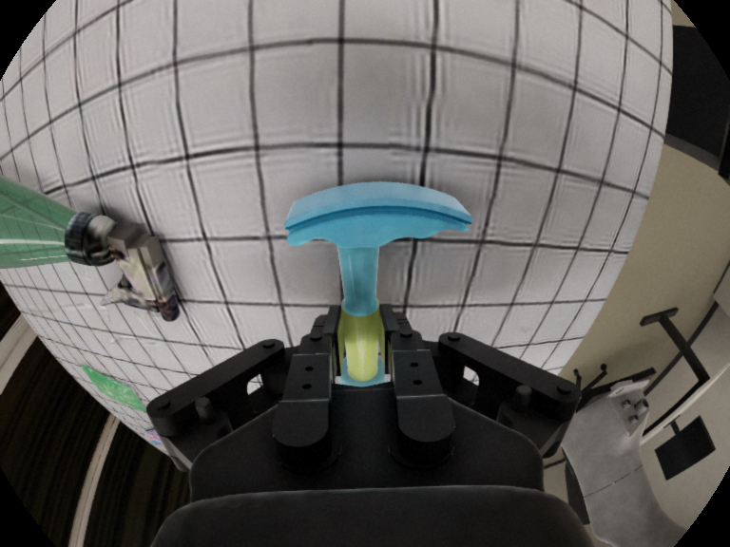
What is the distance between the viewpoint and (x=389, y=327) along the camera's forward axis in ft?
0.395

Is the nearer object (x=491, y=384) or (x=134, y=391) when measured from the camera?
(x=491, y=384)

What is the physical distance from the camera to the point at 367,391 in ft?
0.252

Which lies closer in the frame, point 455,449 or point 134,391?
point 455,449

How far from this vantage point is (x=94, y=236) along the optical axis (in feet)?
0.350

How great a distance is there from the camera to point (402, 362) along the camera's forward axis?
0.267 ft

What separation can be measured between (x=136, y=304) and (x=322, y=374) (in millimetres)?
159

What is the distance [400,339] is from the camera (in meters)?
0.107

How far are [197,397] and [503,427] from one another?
85 mm

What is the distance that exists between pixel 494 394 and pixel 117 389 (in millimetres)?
430

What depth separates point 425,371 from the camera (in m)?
0.075

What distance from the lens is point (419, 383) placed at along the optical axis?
0.236 feet

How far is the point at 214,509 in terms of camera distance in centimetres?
2.0

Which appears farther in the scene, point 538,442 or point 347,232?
point 347,232

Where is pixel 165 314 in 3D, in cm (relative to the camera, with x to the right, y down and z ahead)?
(-12.9, 2.7, 15.2)

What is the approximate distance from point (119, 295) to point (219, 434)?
0.155 m

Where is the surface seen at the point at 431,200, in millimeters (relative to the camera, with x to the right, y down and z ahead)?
(25, -28, 105)
